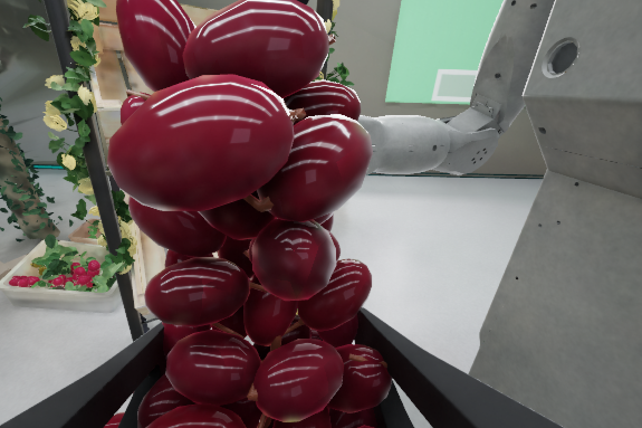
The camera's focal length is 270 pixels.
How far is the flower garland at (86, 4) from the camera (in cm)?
43.5
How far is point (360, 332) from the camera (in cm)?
10.1
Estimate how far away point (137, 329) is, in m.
0.679
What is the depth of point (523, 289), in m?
0.342
